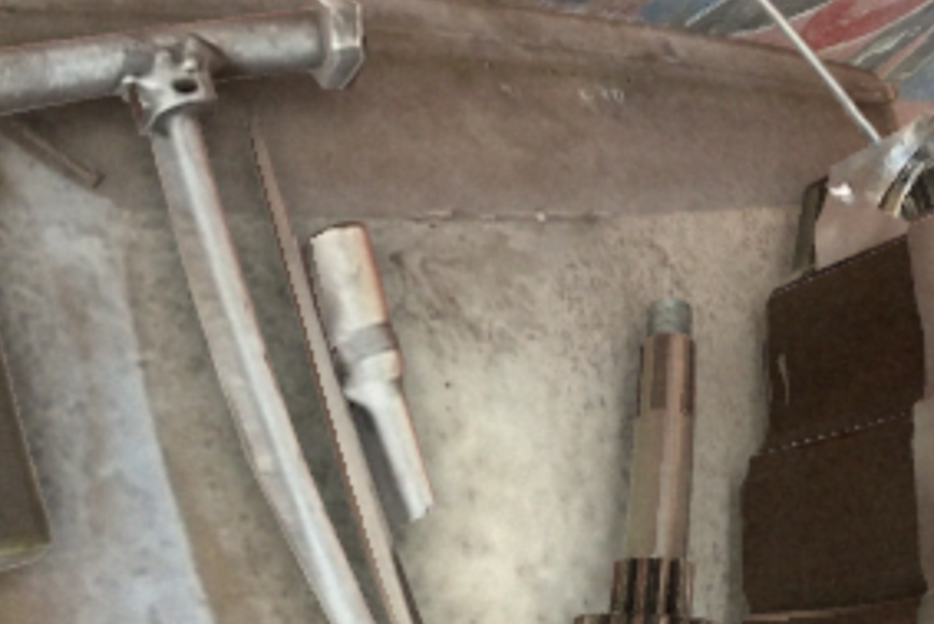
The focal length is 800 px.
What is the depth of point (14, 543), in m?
0.151
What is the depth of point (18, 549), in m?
0.151
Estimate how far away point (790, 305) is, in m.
0.317
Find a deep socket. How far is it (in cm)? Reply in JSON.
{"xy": [338, 269], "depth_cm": 22.3}
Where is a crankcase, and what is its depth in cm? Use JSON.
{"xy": [856, 430], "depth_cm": 24.7}
